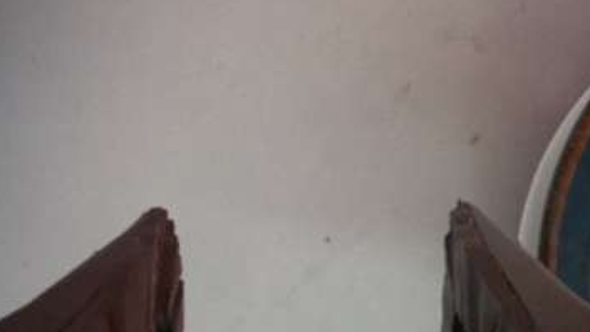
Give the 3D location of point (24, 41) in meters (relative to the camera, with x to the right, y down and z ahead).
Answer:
(-0.075, -0.035, 0.223)

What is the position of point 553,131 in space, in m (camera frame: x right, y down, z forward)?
(0.078, -0.010, 0.230)

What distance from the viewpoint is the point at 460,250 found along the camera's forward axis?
0.089 meters

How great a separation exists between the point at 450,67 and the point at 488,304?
0.537 feet

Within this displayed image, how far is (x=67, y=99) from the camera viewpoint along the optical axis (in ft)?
0.726

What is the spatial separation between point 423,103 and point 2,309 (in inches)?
5.17

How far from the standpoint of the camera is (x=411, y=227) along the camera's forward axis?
8.77 inches

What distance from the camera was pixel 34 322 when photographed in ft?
0.240

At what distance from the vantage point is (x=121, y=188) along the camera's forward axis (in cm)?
21.9

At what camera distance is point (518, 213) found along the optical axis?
0.225m

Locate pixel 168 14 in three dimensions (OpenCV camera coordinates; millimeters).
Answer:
(-36, -43, 227)

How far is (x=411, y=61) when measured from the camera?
0.230 meters

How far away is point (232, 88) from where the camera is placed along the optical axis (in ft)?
0.738

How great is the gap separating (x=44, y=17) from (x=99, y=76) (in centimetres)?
2.2

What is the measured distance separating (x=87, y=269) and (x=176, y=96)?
141 mm

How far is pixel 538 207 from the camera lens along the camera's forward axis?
0.542 feet
